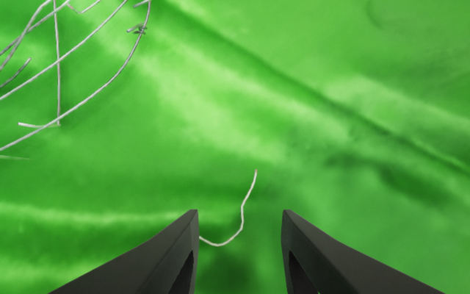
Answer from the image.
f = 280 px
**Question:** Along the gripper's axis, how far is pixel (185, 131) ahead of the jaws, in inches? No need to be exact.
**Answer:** Pixel (185, 131) is 2 inches ahead.

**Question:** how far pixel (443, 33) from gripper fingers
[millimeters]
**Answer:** Something like 151 millimeters.

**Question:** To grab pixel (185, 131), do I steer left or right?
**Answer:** Going by the photo, left.

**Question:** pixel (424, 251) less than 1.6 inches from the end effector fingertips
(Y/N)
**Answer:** N

